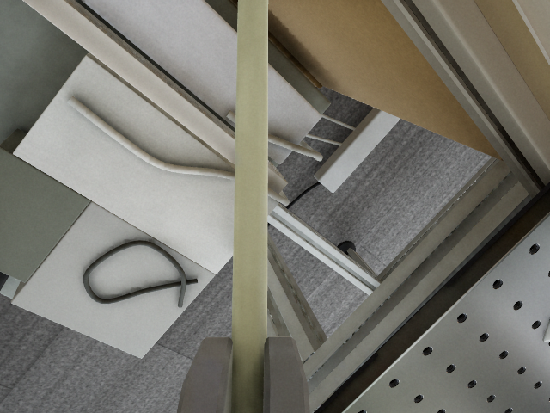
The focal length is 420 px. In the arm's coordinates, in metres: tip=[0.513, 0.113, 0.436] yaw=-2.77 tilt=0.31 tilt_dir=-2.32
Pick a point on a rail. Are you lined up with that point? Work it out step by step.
Rail: pixel (162, 85)
Spot straight below the gripper: (169, 94)
Offset right in the image: about -0.005 m
Offset up in the image: about 0.008 m
Image right, in the arm's axes = (cos(yaw), sin(yaw)) = (cos(-2.77), sin(-2.77)) = (-0.932, -0.363)
Image up, in the arm's axes = (-sin(yaw), cos(yaw)) = (0.363, -0.932)
Move = offset right * image right + offset up * image up = -0.005 * (-0.932, -0.363) + 0.008 * (0.363, -0.932) = (0.008, -0.006) m
Goal = tip + move = (0.513, 0.113) + (0.008, -0.006) = (0.521, 0.107) m
Length of the move = sqrt(0.008^2 + (-0.006)^2) = 0.010 m
Lined up (within 0.02 m)? 0.010 < 0.02, so yes
